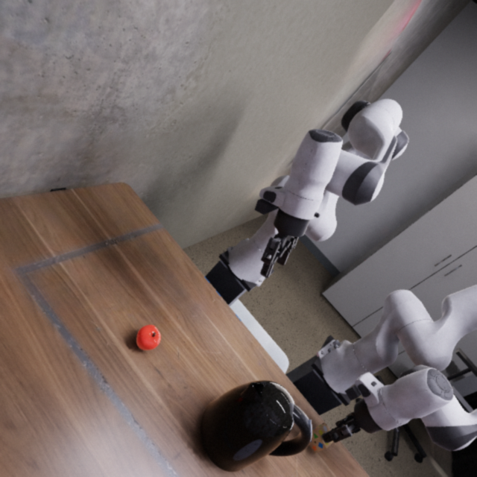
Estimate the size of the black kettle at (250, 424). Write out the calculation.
Real span ≈ 24.1 cm
Edges: (201, 439), (301, 409)
Span in the image = √((301 - 201)² + (439 - 409)²) = 104 px
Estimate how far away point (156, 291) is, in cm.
98.0
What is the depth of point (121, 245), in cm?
101.5
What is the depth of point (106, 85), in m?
0.842
